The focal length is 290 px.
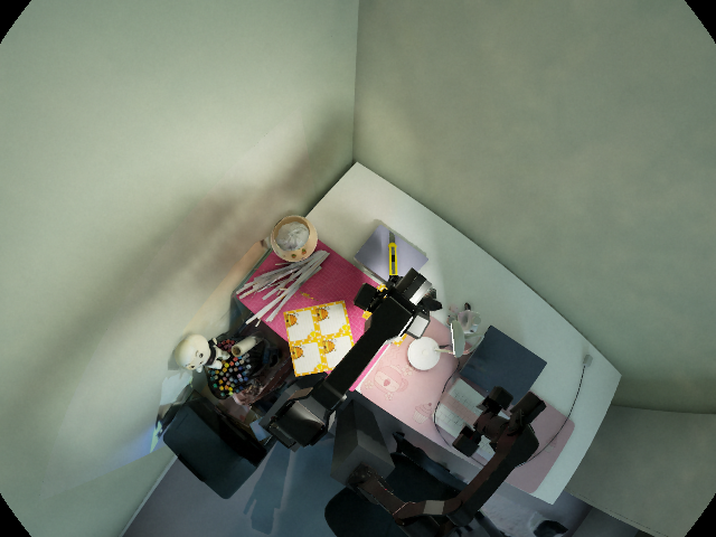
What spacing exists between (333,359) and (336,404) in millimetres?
411

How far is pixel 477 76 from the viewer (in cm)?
44.1

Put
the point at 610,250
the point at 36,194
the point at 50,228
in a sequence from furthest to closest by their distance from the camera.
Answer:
the point at 610,250
the point at 50,228
the point at 36,194

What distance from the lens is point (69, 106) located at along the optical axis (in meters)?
0.168

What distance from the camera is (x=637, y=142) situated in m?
0.299

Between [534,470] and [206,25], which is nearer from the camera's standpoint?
[206,25]

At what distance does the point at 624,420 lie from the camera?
0.898 meters

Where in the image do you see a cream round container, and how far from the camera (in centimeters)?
(303, 250), 80.2 centimeters

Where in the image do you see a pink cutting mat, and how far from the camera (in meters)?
[342,284], 0.867 meters

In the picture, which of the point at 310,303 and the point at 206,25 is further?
the point at 310,303

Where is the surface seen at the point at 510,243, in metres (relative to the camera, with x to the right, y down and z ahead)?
(0.464, -0.076, 0.800)

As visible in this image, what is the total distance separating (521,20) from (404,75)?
0.307 m

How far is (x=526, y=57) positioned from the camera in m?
0.340

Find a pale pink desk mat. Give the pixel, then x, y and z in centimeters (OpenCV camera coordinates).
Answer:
(407, 402), at (14.6, 39.1, 78.3)

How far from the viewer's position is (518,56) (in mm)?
349

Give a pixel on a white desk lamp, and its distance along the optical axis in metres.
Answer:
[420,350], 0.800 metres

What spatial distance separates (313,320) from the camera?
83.5 cm

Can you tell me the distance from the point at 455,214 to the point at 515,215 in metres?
0.219

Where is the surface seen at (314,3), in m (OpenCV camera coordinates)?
(-0.075, -0.461, 0.355)

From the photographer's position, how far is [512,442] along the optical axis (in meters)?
0.407

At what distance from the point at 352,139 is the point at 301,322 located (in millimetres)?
607
